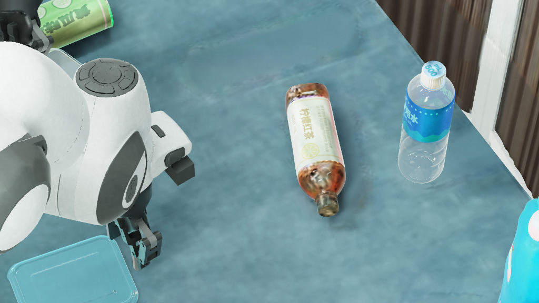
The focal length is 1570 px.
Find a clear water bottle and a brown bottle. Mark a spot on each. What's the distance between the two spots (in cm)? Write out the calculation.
Clear water bottle: at (427, 152), depth ≈ 204.2 cm
Brown bottle: at (300, 109), depth ≈ 210.8 cm
Difference in the image plane ≈ 17.3 cm
Depth difference = 210.8 - 204.2 = 6.6 cm
Distance = √(difference in the image plane² + depth difference²) = √(17.3² + 6.6²) = 18.5 cm
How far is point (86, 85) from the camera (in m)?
1.71
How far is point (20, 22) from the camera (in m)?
2.00
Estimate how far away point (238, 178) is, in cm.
211.2
